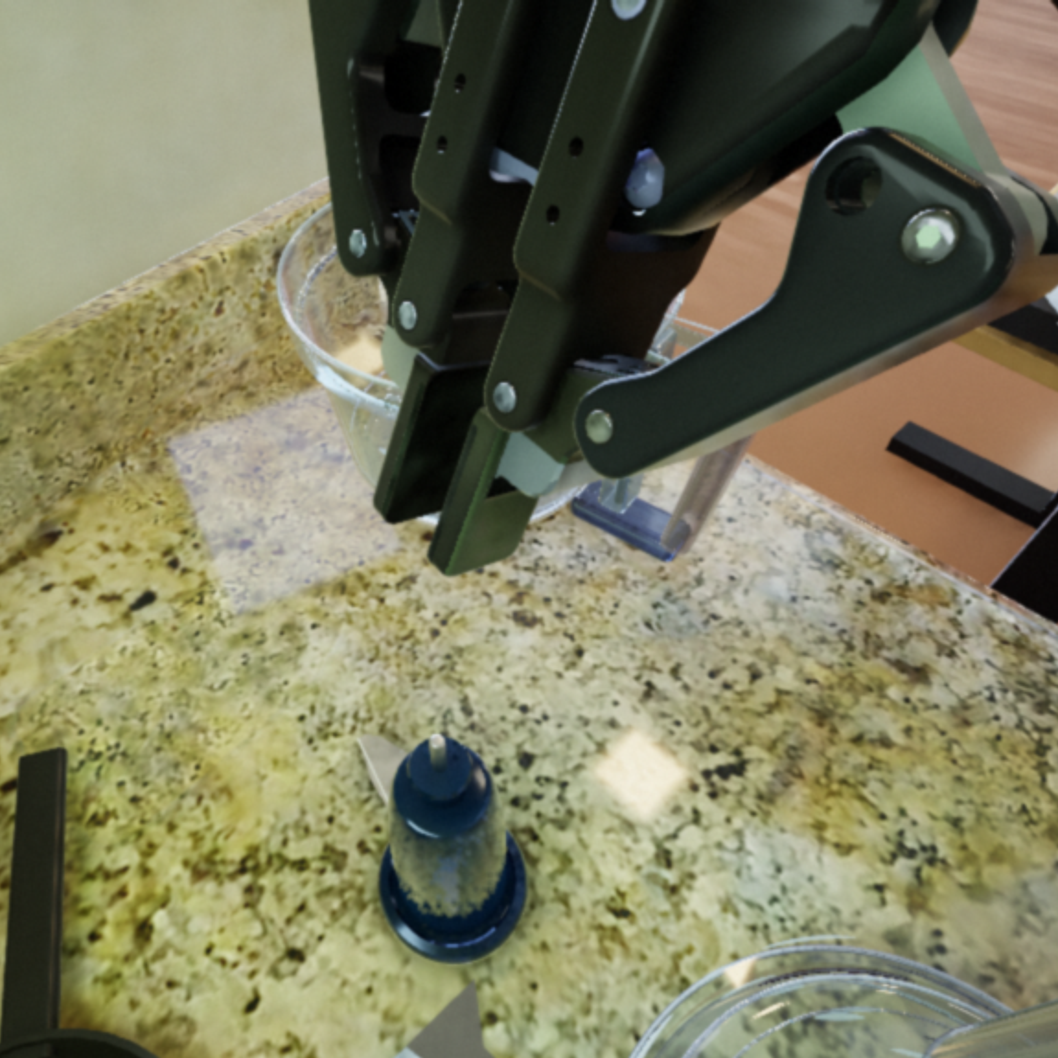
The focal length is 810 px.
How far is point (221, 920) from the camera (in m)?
0.36
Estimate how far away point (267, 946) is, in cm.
35.2
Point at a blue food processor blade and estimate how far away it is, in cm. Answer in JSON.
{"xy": [438, 819], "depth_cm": 25.7}
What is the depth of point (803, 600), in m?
0.45
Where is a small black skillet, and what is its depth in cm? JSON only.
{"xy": [32, 902], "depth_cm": 33.3}
